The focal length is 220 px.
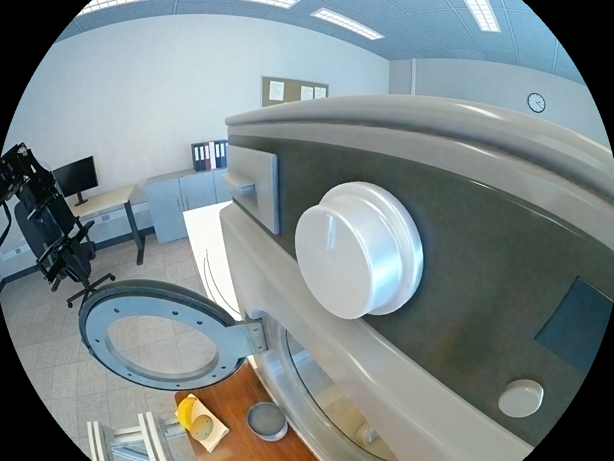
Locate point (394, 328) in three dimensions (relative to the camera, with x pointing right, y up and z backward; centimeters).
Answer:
(3.4, -3.8, -7.4)

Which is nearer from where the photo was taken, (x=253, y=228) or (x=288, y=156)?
(x=288, y=156)

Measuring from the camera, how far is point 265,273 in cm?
13.9

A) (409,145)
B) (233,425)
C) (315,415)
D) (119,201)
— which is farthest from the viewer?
(119,201)

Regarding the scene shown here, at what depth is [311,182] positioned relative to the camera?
0.317 ft

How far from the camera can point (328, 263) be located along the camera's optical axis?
0.07 m

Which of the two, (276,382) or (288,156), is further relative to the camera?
(276,382)

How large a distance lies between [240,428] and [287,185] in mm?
456

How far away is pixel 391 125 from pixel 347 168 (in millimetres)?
23

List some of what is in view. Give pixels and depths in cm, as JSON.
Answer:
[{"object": "potato", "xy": [202, 425], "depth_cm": 24.7}, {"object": "yellow banana", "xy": [186, 415], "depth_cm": 26.5}, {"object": "can", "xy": [258, 421], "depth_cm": 25.6}, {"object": "grey washing machine soap drawer", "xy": [249, 171], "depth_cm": 14.5}, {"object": "washing machine dial", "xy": [363, 274], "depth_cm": 5.5}, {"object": "grey washing machine door", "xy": [131, 330], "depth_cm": 18.7}]

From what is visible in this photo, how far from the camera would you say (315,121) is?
8.9 cm

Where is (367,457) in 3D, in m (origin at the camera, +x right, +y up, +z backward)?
(0.078, -0.294, -0.162)

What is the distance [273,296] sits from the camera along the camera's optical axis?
0.14 metres

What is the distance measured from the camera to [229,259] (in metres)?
0.24

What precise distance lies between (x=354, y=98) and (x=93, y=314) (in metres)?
0.31

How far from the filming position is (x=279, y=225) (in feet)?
0.45

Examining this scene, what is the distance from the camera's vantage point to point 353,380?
3.17 inches

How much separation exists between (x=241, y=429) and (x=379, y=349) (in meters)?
0.42
